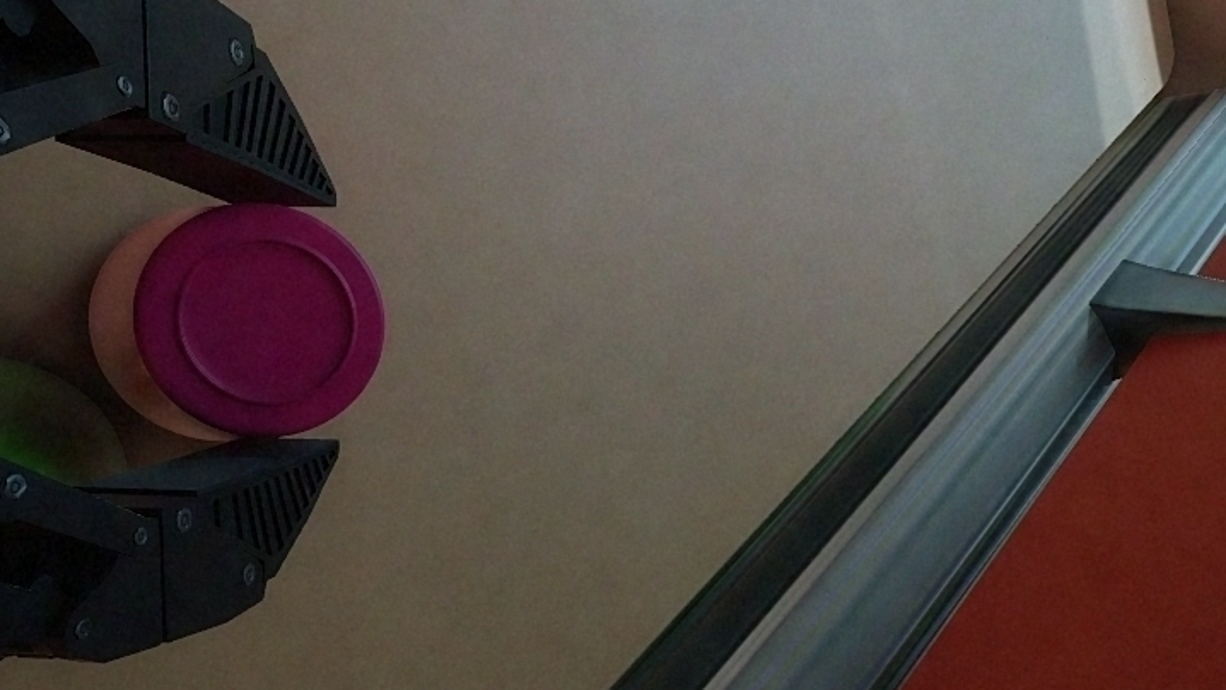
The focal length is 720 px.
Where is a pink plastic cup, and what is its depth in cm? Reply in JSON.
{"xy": [233, 344], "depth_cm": 16.4}
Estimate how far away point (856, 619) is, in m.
0.34
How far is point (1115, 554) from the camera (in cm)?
32.8
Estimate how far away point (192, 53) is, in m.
0.13
